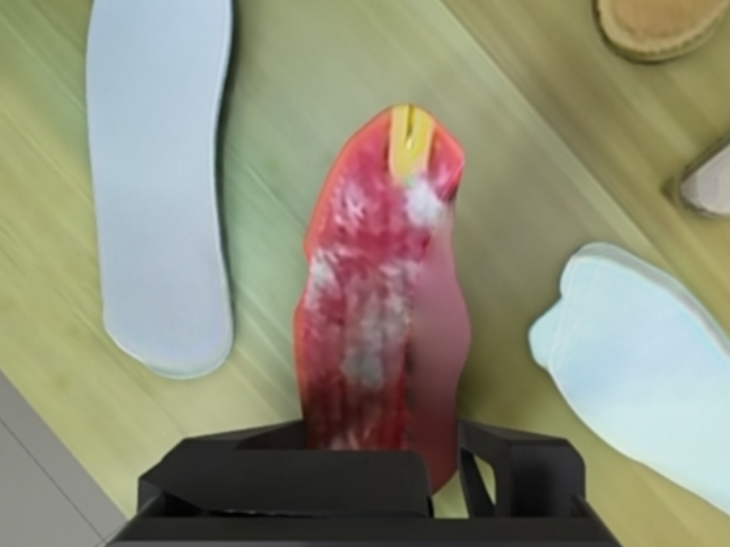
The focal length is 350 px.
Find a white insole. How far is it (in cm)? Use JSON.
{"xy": [691, 415], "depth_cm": 17.7}
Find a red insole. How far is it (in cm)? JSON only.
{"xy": [398, 199], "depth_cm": 13.7}
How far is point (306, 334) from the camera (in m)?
0.152
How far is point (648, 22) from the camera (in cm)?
16.2
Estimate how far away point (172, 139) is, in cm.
16.8
